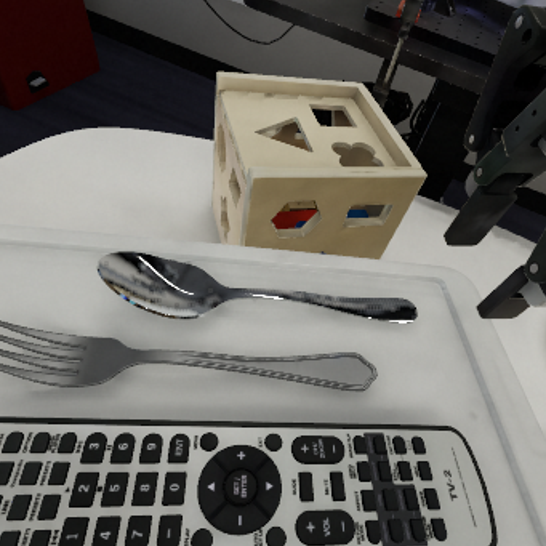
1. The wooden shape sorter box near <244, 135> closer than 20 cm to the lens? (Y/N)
N
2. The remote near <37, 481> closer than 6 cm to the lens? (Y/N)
N
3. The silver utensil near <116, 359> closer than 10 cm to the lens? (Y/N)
N
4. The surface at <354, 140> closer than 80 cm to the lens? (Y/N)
Y
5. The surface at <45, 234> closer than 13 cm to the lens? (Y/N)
N
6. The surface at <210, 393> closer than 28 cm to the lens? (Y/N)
Y
